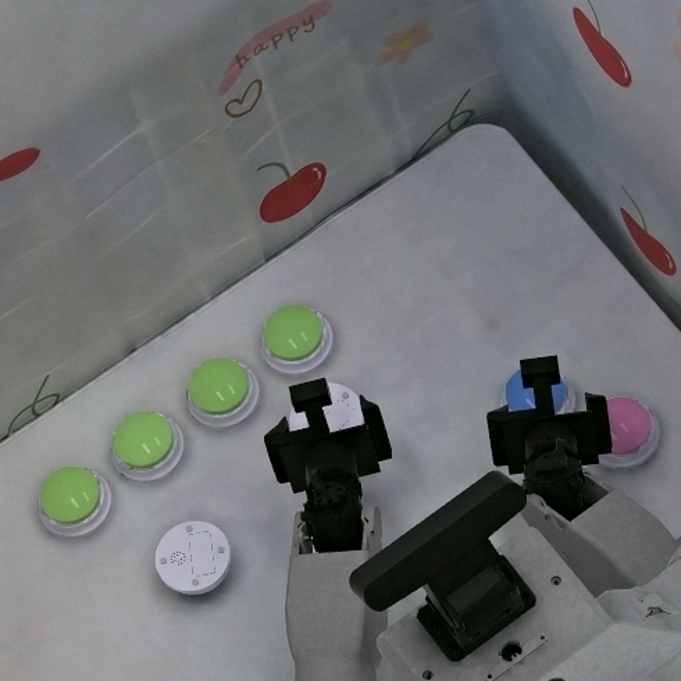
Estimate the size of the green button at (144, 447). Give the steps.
Real size ≈ 8.6 cm
Opposite edges: (111, 447), (184, 447)
Size in the image = 184 − 111 = 73 px
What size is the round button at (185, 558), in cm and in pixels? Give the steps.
Real size ≈ 8.7 cm
Opposite edges: (155, 558), (230, 558)
Size in the image = 230 − 155 = 75 px
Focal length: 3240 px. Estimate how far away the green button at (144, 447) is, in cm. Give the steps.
Distance = focal length × real size / size in the image = 3240 × 8.6 / 73 = 381.7 cm
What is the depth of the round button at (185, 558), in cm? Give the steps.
Distance = focal length × real size / size in the image = 3240 × 8.7 / 75 = 375.8 cm
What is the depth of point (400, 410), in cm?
382.7
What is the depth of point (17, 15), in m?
3.275
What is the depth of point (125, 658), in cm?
373.2
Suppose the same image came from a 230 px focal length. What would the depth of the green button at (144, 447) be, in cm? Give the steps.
Distance = focal length × real size / size in the image = 230 × 8.6 / 73 = 27.1 cm
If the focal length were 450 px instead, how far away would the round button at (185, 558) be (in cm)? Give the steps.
Distance = focal length × real size / size in the image = 450 × 8.7 / 75 = 52.2 cm
